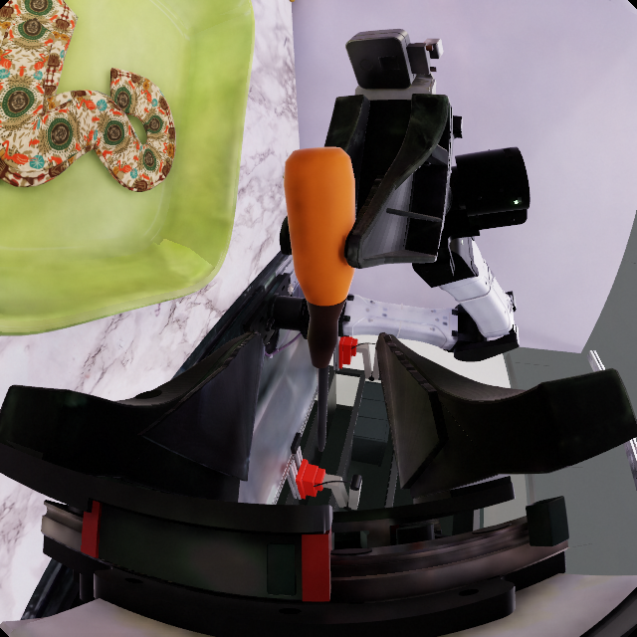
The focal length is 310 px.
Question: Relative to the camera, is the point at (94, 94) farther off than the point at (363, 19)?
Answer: no

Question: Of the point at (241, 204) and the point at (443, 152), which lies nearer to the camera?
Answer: the point at (443, 152)

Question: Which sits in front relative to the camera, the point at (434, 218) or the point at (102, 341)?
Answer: the point at (434, 218)

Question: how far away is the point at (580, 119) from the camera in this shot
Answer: 0.415 meters

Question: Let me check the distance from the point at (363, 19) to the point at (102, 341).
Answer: 0.770 meters

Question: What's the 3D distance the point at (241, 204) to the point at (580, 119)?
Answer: 0.787 meters

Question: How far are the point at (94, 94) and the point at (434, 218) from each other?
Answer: 0.276 meters

